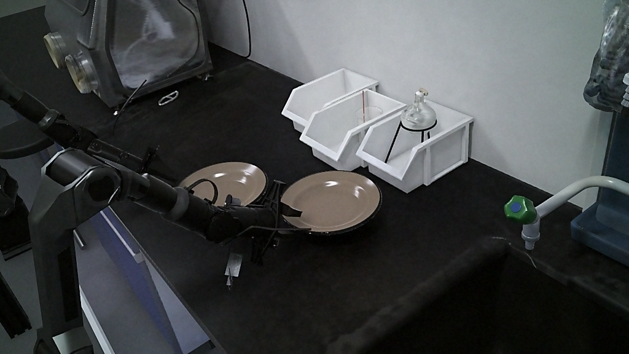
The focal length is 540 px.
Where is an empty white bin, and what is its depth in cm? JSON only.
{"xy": [308, 101], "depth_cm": 157.7}
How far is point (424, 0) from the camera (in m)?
1.247
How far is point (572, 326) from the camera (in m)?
1.040
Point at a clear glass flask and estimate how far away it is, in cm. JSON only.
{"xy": [413, 120], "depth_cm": 124.5}
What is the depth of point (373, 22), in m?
1.423
